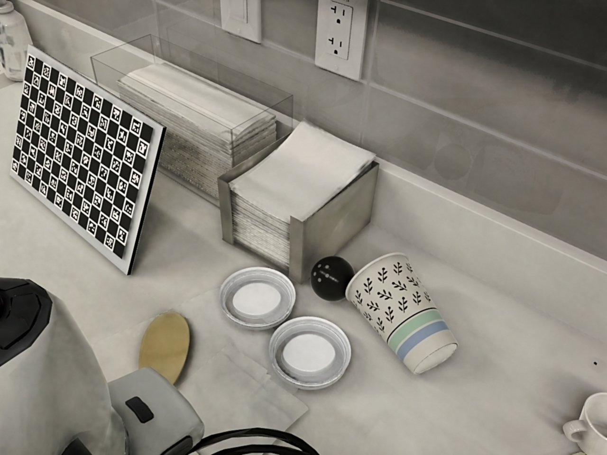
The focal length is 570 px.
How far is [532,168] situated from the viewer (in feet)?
2.113

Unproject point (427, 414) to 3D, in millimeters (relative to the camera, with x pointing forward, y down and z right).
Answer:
(610, 200, 132)

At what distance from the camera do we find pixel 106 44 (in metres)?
1.021

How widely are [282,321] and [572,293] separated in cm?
34.7

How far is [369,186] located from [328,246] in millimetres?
98

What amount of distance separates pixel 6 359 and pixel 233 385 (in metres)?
0.423

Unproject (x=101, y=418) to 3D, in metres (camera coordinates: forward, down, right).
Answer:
(0.285, 0.095, -0.101)

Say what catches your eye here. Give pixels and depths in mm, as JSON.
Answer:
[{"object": "checkered calibration board", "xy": [63, 148], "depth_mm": 780}, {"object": "paper cup", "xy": [380, 281], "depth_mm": 653}, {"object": "metal napkin holder", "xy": [335, 230], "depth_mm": 743}]

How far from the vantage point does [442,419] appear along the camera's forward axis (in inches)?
23.90

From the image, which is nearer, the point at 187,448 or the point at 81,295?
the point at 187,448

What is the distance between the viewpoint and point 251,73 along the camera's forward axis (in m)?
0.850

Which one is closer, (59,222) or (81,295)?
(81,295)

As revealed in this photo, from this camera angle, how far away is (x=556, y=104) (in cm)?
59.0

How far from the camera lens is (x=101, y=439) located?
0.942 ft

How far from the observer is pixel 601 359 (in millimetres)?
670

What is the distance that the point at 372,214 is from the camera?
2.701 ft

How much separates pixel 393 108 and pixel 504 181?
6.45 inches
